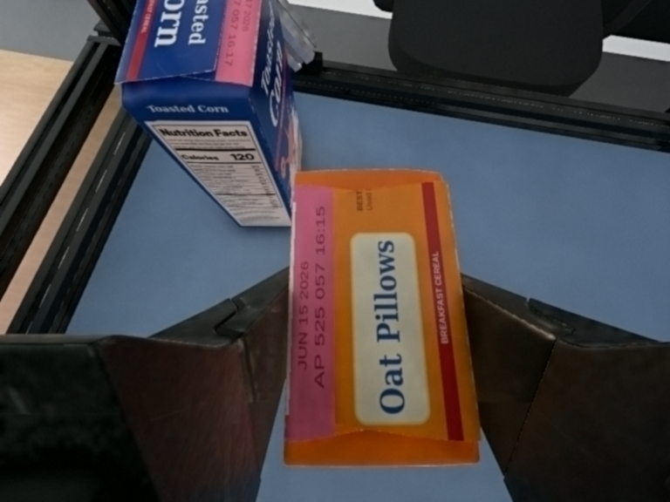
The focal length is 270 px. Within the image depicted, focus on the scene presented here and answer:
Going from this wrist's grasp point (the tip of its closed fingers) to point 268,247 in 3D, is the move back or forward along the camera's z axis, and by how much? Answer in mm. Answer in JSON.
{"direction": "forward", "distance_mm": 99}

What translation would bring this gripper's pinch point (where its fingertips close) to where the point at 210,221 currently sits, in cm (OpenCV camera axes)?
(-10.2, -3.2, 10.5)

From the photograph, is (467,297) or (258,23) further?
(258,23)

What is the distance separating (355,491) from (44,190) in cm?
29.9

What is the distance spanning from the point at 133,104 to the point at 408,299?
0.347 feet

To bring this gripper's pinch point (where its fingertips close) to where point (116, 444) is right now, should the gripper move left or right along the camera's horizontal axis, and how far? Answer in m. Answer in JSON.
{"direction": "left", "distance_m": 0.030}

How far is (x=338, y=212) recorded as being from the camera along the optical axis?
7.3 cm

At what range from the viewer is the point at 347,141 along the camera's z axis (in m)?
0.220

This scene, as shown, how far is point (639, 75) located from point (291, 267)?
1.910 meters

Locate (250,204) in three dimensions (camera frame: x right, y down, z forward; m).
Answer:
(-0.049, -0.027, 0.160)

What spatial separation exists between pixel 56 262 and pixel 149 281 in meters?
0.058

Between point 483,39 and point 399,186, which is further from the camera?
point 483,39

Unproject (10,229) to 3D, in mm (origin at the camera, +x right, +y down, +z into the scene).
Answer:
(-221, -15, 186)

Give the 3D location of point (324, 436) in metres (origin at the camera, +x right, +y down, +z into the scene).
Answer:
(-0.002, 0.041, 0.060)

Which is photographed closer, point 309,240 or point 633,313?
point 309,240

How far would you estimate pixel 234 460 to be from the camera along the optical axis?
0.045m

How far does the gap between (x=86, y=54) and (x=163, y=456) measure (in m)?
0.325

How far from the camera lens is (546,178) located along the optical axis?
0.211 metres

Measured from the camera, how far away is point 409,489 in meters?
0.157

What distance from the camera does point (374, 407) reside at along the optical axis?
6.1 cm

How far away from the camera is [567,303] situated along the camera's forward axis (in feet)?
0.607

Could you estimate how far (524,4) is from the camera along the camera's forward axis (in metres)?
0.642

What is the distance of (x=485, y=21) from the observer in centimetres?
62.8

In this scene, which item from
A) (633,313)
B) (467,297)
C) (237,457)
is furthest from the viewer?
(633,313)

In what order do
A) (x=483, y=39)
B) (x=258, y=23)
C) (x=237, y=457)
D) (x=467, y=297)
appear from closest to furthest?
(x=237, y=457) → (x=467, y=297) → (x=258, y=23) → (x=483, y=39)

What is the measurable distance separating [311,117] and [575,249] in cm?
22.3

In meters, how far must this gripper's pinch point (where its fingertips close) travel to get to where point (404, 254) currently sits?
0.029
